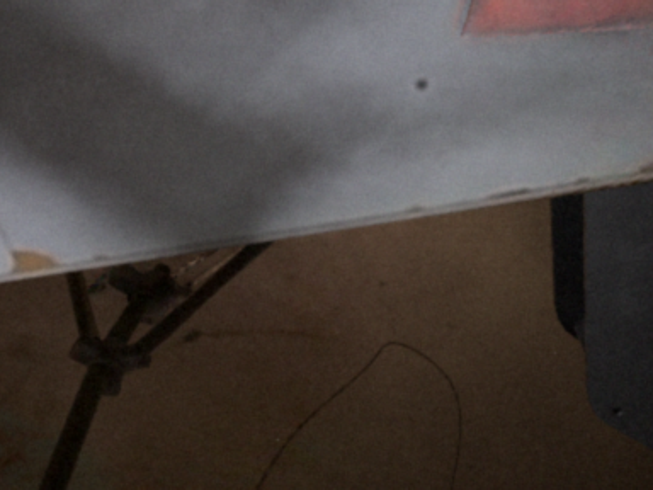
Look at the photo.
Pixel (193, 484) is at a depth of 58 inches.
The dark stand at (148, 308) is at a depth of 32 inches.
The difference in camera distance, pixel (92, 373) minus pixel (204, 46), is 19 inches.
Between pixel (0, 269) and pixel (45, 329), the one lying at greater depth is pixel (45, 329).
